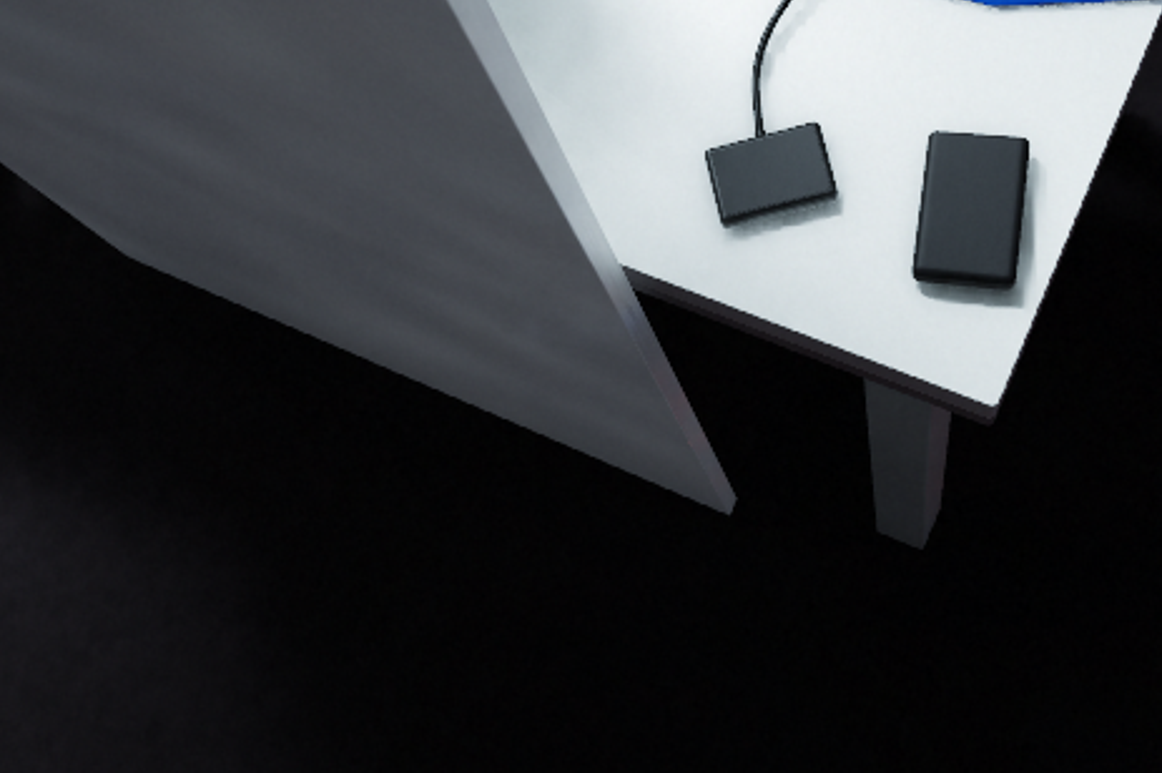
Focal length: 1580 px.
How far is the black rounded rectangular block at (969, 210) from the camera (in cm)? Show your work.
True size ≈ 9.4 cm
Edges: (962, 285), (978, 133)
Apparent size = √((978 − 962)² + (285 − 133)²) = 153 px
Depth = focal length × true size ÷ apparent size = 1580 × 9.4 ÷ 153 = 97.1 cm
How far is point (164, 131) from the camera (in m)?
1.136
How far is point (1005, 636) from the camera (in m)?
1.580
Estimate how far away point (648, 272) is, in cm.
98.1
